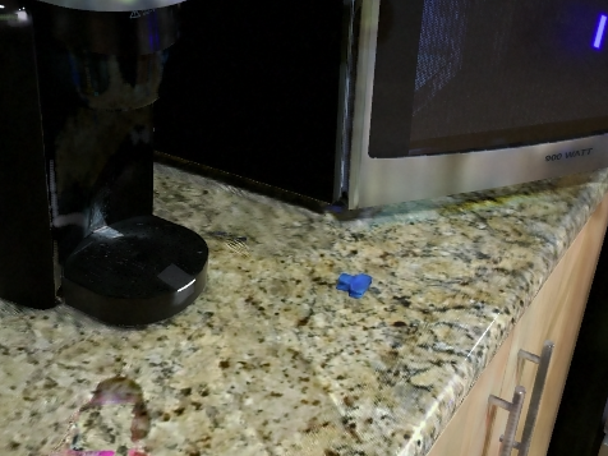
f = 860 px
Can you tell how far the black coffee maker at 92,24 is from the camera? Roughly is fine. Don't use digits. fifty-nine centimetres
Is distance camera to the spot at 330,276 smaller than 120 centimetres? yes
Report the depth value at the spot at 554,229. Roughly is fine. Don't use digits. eighty-seven centimetres
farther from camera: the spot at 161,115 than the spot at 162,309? yes
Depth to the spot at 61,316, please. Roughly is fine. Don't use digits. seventy-four centimetres
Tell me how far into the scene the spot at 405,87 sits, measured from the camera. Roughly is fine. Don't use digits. seventy-eight centimetres
